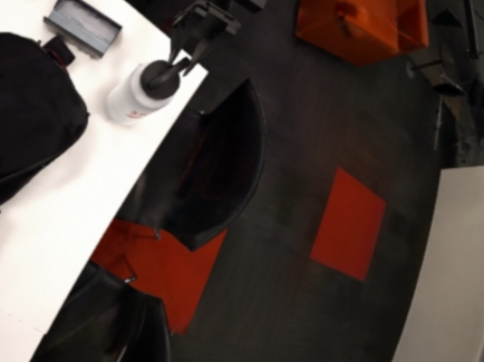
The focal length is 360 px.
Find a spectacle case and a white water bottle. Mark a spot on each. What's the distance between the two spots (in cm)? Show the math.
Spectacle case: at (93, 37), depth ≈ 76.4 cm
White water bottle: at (133, 104), depth ≈ 64.7 cm
Gap in the image plane ≈ 22.8 cm
Depth gap = 76.4 - 64.7 = 11.7 cm
Total distance = √(gap in the image plane² + depth gap²) = √(22.8² + 11.7²) = 25.6 cm
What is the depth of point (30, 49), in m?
0.592
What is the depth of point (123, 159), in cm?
80.3
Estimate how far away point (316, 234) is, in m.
2.087
